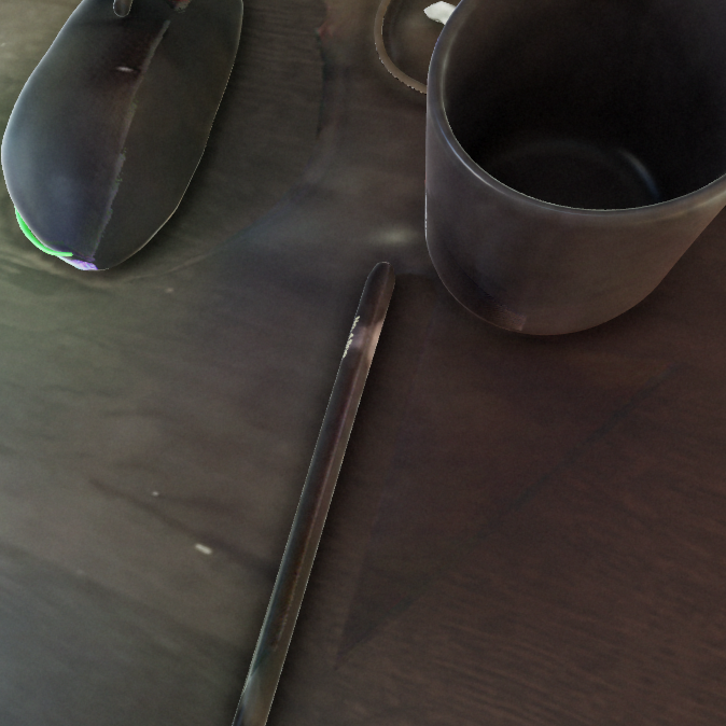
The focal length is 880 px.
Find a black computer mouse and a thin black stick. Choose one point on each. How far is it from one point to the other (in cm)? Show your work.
Black computer mouse: pixel (112, 113), depth ≈ 28.5 cm
Thin black stick: pixel (378, 284), depth ≈ 27.8 cm
Difference in the image plane ≈ 10.3 cm
Depth difference = 28.5 - 27.8 = 0.7 cm
Total distance = sqrt(difference in the image plane^2 + depth difference^2) = sqrt(10.3^2 + 0.7^2) = 10.3 cm
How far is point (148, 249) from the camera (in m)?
0.31
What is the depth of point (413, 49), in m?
0.31
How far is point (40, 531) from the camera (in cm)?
28.8
